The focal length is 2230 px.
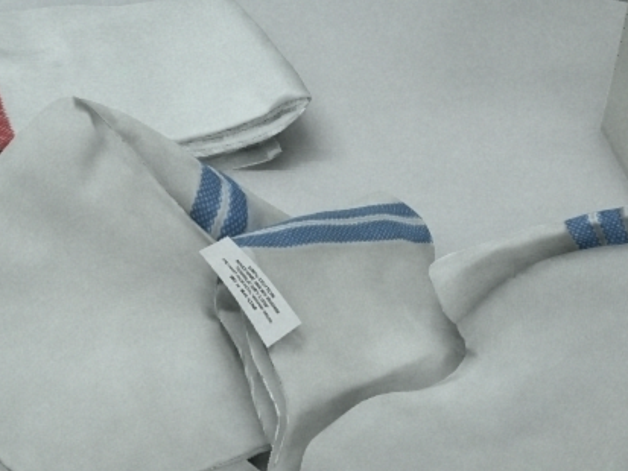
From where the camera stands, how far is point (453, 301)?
0.92 metres

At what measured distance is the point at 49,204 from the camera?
0.90 meters

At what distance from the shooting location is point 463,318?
92.6 cm

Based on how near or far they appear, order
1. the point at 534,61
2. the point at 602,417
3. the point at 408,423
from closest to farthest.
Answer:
the point at 602,417 < the point at 408,423 < the point at 534,61

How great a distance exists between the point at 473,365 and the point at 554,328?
0.156 ft

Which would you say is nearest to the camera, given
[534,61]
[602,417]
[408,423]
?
[602,417]

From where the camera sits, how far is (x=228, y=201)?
925 mm

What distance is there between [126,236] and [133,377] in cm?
5.8

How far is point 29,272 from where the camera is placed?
2.973ft

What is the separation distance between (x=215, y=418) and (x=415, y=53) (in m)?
0.39

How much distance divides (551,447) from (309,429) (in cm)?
11.4

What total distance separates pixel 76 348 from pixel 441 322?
0.16 metres

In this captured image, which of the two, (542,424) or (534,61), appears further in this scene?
(534,61)

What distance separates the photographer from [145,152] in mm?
910

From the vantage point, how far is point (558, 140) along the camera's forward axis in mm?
1154

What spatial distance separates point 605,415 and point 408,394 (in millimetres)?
107

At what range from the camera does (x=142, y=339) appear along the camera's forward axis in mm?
900

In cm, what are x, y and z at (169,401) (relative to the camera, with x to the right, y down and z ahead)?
(-5.8, 6.6, 88.6)

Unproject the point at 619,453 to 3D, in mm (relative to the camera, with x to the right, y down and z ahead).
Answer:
(109, 78, 792)

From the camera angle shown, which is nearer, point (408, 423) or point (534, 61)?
point (408, 423)

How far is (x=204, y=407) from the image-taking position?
2.915ft

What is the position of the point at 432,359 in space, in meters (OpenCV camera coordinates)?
(0.049, 0.051, 0.922)
